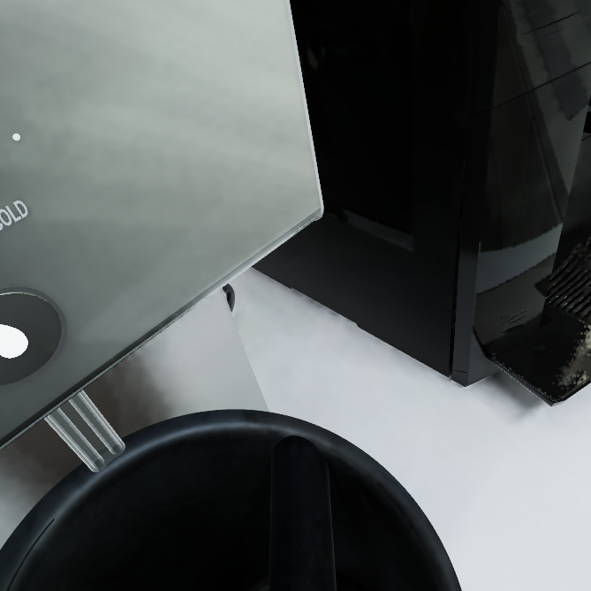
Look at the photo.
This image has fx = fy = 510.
[request] If you measured from the camera, would point 420,579 or point 574,289 be closer?
A. point 420,579
B. point 574,289
[reply] A.
[request] Along the viewing direction, how far away is point 143,394?
A. 42.8 cm
B. 25.3 cm
[reply] B.
[request] Give me the depth of point 109,569.
A. 34.1 cm
B. 14.5 cm
C. 22.2 cm
[reply] C.
[request] Give me the depth of point 413,458.
A. 36.7 cm
B. 18.7 cm
C. 9.5 cm
[reply] A.
[request] From the camera's point of view, is point 367,484 or point 238,242 farther away?
A. point 367,484
B. point 238,242
[reply] A.
